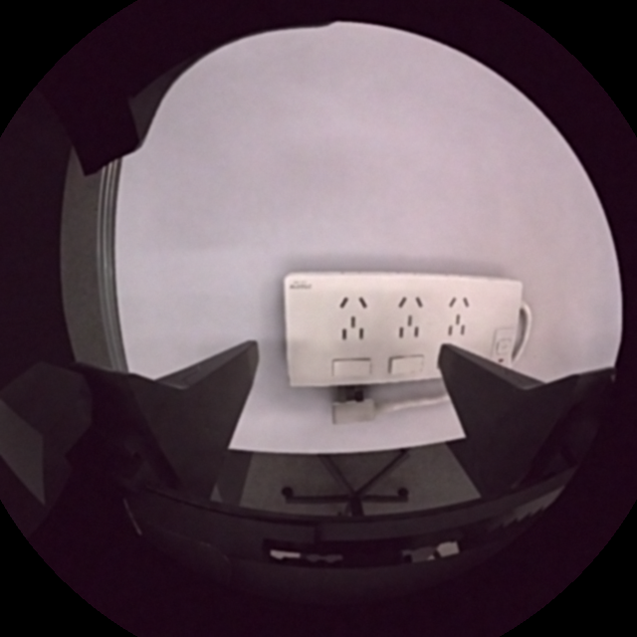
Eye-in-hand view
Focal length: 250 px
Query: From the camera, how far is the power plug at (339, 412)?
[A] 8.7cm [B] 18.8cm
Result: B
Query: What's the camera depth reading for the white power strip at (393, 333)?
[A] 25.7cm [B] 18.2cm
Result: B
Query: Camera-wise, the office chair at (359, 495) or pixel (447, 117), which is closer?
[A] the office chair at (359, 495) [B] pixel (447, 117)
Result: B
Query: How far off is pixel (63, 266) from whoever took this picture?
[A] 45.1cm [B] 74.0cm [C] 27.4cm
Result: B
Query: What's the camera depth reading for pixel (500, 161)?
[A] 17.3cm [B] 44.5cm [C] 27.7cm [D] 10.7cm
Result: A
